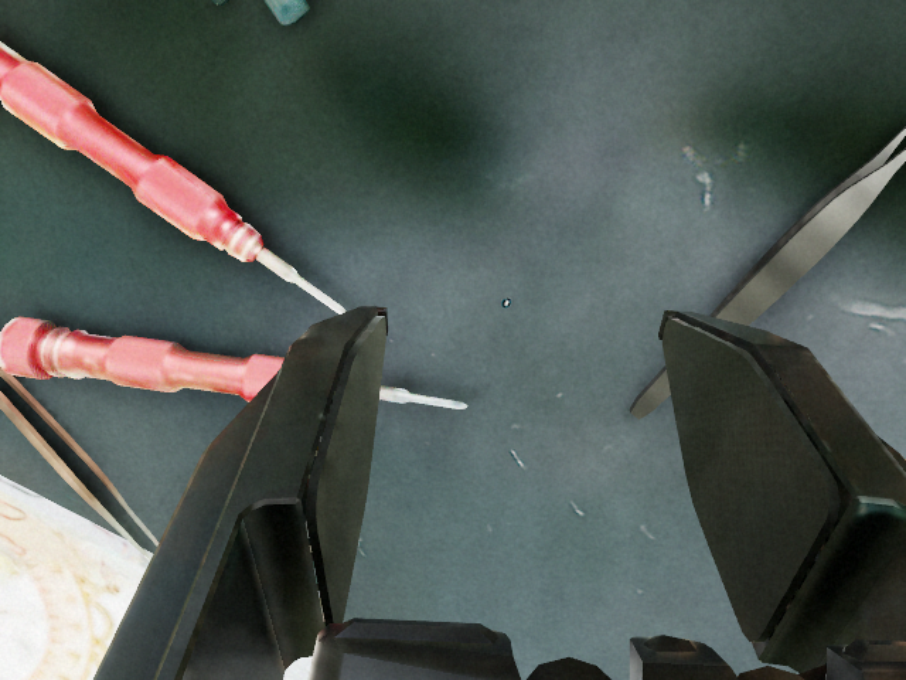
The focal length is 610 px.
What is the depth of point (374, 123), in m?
0.14
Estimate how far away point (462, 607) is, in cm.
18.1
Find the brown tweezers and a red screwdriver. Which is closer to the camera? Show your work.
Brown tweezers: at (29, 432), depth: about 17.3 cm
Red screwdriver: at (174, 183), depth: about 14.3 cm
Comparison: 14.3 < 17.3
Answer: red screwdriver
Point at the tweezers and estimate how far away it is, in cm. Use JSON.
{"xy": [820, 223], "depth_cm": 13.4}
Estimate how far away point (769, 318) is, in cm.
14.6
